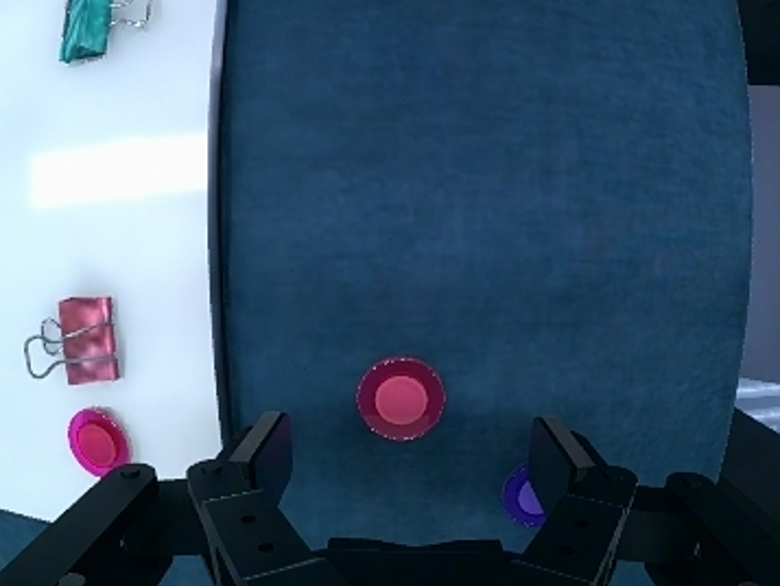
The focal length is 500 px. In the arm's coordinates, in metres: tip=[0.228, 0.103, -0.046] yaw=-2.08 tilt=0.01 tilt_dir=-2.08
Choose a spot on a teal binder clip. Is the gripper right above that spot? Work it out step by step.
Teal binder clip: at (88, 1)
Spot straight below the gripper: (409, 415)
Error right in the image ≈ -0.119 m
Error up in the image ≈ 0.154 m
Image right, in the arm's axes = (cos(yaw), sin(yaw)) = (cos(-2.08), sin(-2.08)) = (-0.487, -0.873)
Image up, in the arm's axes = (-sin(yaw), cos(yaw)) = (0.873, -0.487)
Move = error right × image right + error up × image up = -0.119 × (-0.487, -0.873) + 0.154 × (0.873, -0.487) = (0.192, 0.029) m
Target = tip + move = (0.228, 0.103) + (0.192, 0.029) = (0.420, 0.132) m
Distance to move = √(0.192² + 0.029²) = 0.194 m
Lined up (within 0.02 m)? 0.194 ≥ 0.02, so no
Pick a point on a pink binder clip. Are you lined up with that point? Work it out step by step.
Pink binder clip: at (79, 315)
Spot straight below the gripper: (409, 415)
Error right in the image ≈ -0.121 m
Error up in the image ≈ 0.036 m
Image right, in the arm's axes = (cos(yaw), sin(yaw)) = (cos(-2.08), sin(-2.08)) = (-0.487, -0.873)
Image up, in the arm's axes = (-sin(yaw), cos(yaw)) = (0.873, -0.487)
Move = error right × image right + error up × image up = -0.121 × (-0.487, -0.873) + 0.036 × (0.873, -0.487) = (0.090, 0.088) m
Target = tip + move = (0.228, 0.103) + (0.090, 0.088) = (0.318, 0.191) m
Distance to move = √(0.090² + 0.088²) = 0.126 m
Lined up (within 0.02 m)? 0.126 ≥ 0.02, so no
